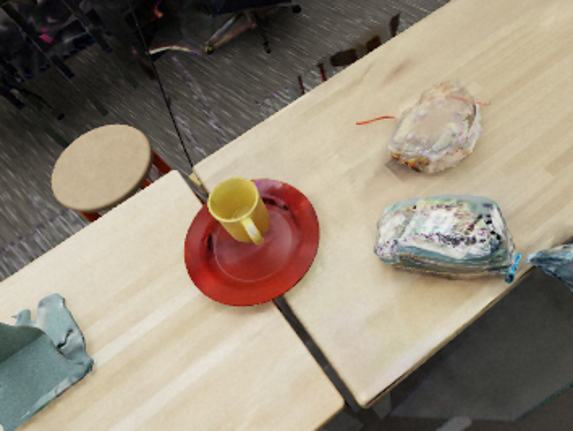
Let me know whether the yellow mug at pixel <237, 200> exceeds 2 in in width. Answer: yes
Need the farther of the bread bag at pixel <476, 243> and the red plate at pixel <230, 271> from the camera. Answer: the red plate
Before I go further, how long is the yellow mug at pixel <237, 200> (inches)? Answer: about 5.0 in
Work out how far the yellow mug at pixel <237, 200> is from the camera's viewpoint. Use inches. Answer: about 30.7 in
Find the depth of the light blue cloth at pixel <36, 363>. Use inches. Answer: about 27.1 in
